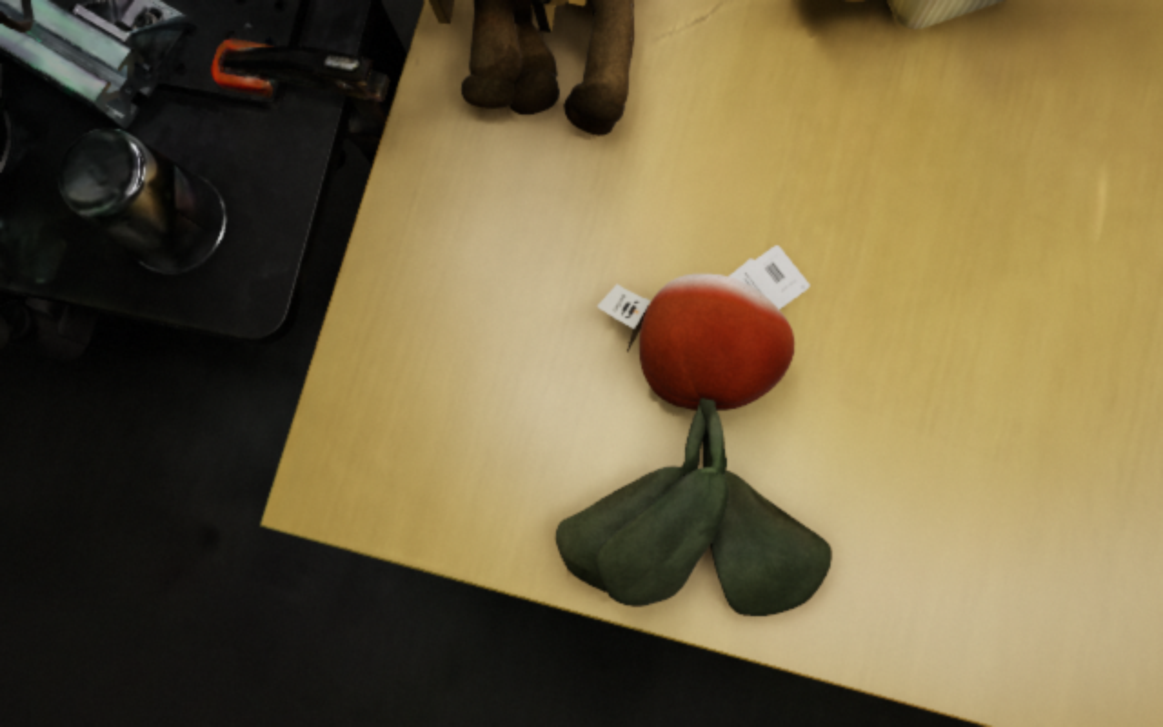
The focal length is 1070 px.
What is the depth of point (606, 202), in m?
0.64
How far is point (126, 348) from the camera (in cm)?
141.4
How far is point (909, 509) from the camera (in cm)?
60.3
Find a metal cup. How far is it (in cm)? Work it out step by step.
Position in the image: (144, 219)
Edge pixels: (72, 141), (214, 253)
Span in pixels = sqrt((214 - 72)^2 + (253 - 141)^2) = 181 px
True span: about 10.5 cm
Distance = focal length * true span / span in pixels = 1070 * 10.5 / 181 = 62.1 cm
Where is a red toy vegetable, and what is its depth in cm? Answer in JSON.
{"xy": [633, 542], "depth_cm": 55.1}
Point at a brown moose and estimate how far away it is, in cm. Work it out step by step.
Position in the image: (497, 59)
Edge pixels: (471, 57), (554, 57)
Span in pixels = 554 - 471 = 83 px
True span: about 5.0 cm
Distance = focal length * true span / span in pixels = 1070 * 5.0 / 83 = 64.5 cm
